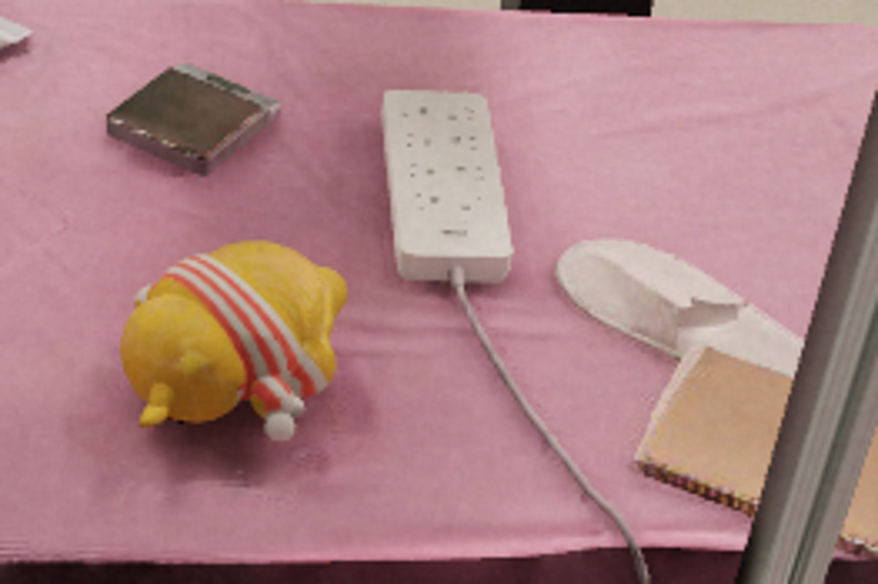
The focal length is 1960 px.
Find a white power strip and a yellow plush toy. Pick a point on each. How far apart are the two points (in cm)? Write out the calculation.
White power strip: at (428, 228), depth ≈ 157.7 cm
Yellow plush toy: at (262, 298), depth ≈ 139.1 cm
Gap in the image plane ≈ 13.6 cm
Depth gap = 157.7 − 139.1 = 18.6 cm
Distance = √(gap in the image plane² + depth gap²) = √(13.6² + 18.6²) = 23.0 cm
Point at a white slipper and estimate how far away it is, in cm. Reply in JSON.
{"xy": [655, 285], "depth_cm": 155.2}
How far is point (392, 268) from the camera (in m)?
1.58
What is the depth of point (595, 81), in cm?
181.0
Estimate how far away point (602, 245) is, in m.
1.62
